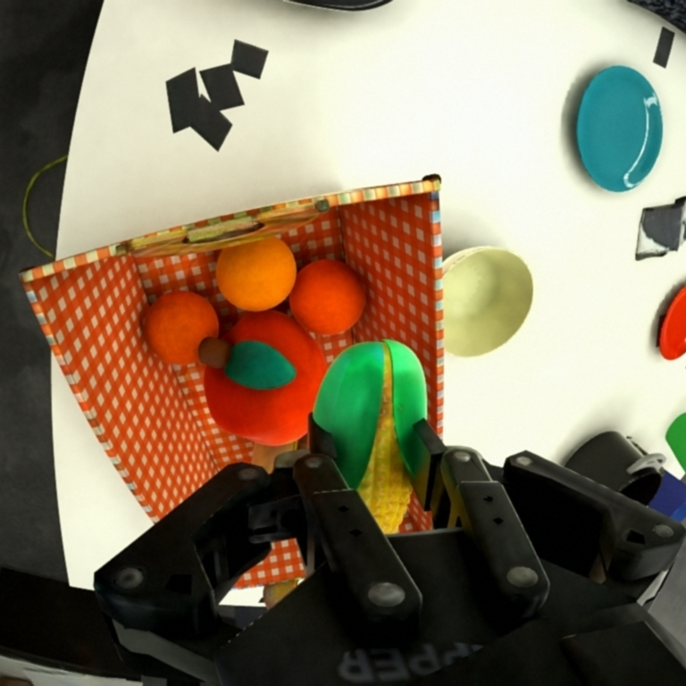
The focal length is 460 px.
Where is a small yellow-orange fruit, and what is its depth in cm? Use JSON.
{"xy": [272, 271], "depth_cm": 24.1}
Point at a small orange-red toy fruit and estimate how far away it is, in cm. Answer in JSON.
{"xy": [328, 303], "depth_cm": 25.5}
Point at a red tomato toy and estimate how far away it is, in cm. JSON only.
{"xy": [264, 402], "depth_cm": 24.4}
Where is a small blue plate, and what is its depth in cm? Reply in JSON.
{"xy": [624, 136], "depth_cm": 26.6}
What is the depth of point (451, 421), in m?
0.39
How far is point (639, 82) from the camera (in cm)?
24.0
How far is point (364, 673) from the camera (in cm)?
5.8
